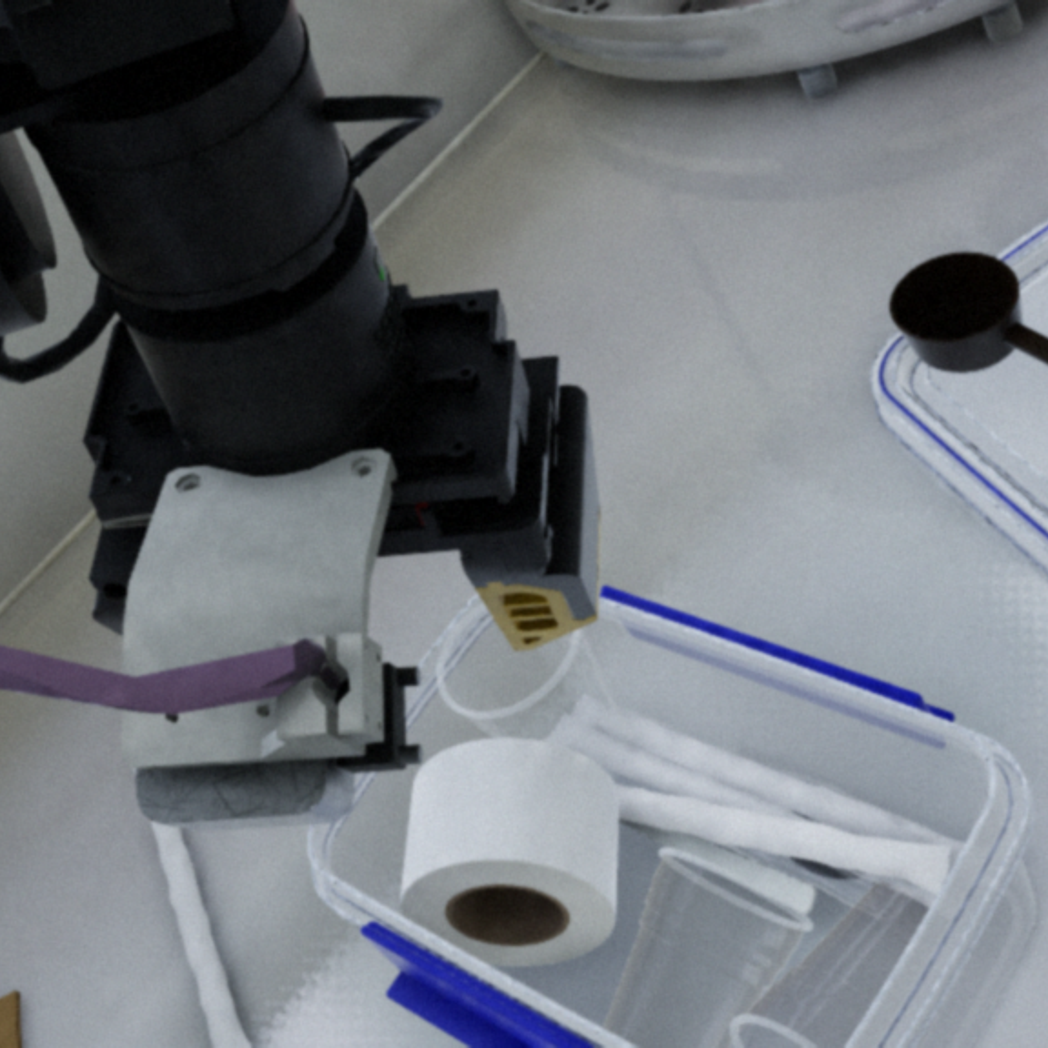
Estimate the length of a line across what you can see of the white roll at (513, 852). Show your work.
Physical size ≈ 6.2 cm
Edges: (406, 849), (616, 855)
Apparent size = √((616 - 406)² + (855 - 849)²) = 210 px
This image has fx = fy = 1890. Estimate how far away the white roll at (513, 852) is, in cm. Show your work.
Depth = focal length · physical size / apparent size = 1890 · 6.2 / 210 = 55.8 cm
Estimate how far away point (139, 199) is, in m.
0.36
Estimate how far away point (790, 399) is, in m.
0.69
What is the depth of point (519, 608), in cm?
46.9
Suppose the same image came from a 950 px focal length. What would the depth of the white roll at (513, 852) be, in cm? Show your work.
Depth = focal length · physical size / apparent size = 950 · 6.2 / 210 = 28.0 cm
